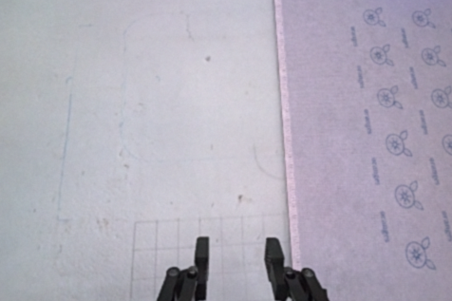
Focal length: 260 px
With respect to the TCP, which is closer, pixel column 212, row 24 or pixel column 367, row 281? Return JSON.
Answer: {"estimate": "pixel column 367, row 281"}
